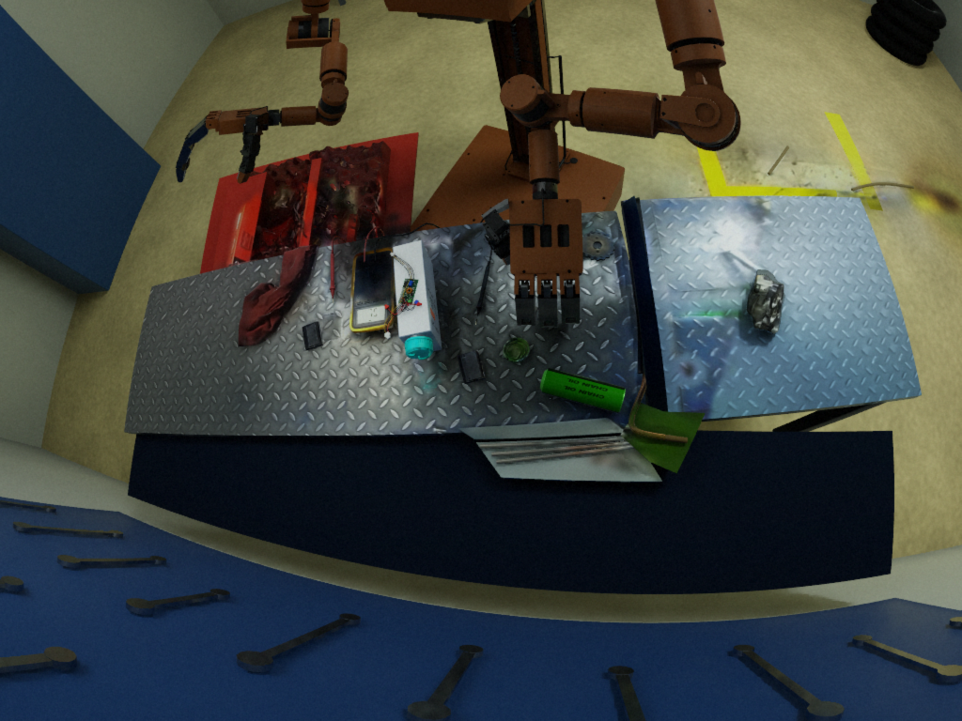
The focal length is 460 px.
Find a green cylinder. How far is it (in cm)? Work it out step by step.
Pixel: (609, 392)
Edges: (541, 379), (623, 400)
Span in the image = sqrt((623 - 541)**2 + (400 - 379)**2) = 85 px
True span ~ 15.2 cm
Distance = focal length * true span / span in the image = 460 * 15.2 / 85 = 82.3 cm
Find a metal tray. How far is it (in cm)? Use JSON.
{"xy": [563, 468], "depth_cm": 80.5}
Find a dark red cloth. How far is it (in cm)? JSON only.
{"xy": [256, 306], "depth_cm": 101.1}
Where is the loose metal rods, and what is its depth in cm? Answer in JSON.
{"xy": [612, 447], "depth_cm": 79.4}
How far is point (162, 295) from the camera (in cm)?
113.3
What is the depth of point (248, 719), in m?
0.26
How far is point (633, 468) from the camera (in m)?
0.78
